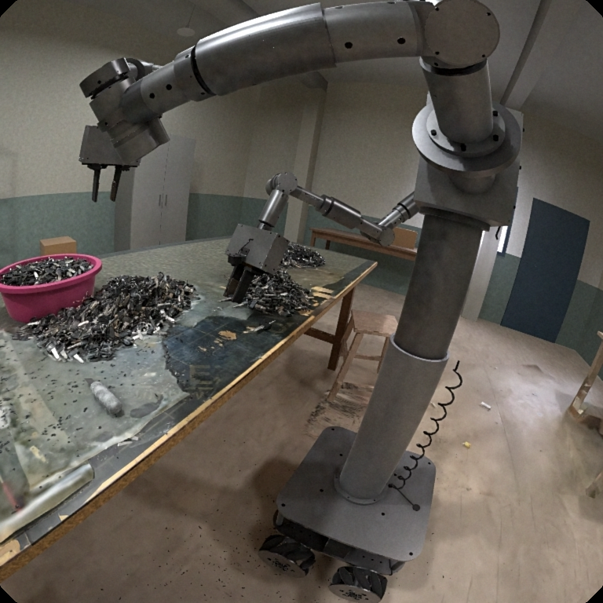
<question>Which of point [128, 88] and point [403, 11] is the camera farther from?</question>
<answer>Point [128, 88].</answer>
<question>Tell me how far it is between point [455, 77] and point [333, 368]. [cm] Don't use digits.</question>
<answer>One hundred ninety-eight centimetres.</answer>
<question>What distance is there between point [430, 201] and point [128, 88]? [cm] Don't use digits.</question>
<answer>Forty-seven centimetres.</answer>
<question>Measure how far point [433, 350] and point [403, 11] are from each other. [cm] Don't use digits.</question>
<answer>Fifty-nine centimetres.</answer>
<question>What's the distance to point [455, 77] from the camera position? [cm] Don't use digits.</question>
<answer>Twenty centimetres.</answer>
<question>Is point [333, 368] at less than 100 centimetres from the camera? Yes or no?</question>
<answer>No.</answer>
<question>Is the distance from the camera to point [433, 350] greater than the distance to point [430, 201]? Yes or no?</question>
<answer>Yes.</answer>
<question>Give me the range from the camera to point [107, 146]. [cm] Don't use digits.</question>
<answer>Forty-five centimetres.</answer>
